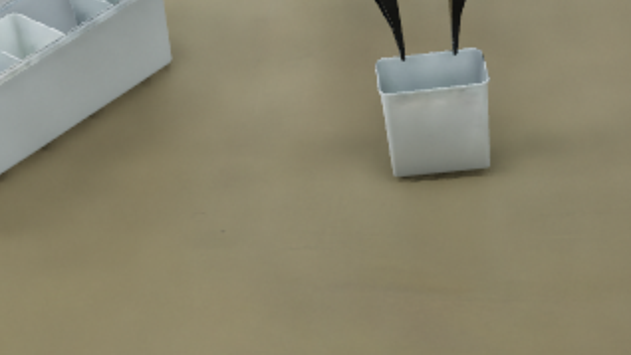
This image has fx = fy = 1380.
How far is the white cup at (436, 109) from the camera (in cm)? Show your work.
True span: about 10.2 cm
Edges: (430, 54), (443, 172)
Span in the image = sqrt((443 - 430)^2 + (172 - 54)^2) = 119 px
Depth = focal length * true span / span in the image = 1380 * 10.2 / 119 = 118.3 cm
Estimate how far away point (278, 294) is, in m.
1.103
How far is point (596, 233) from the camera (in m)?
1.092
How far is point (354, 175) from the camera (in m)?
1.216
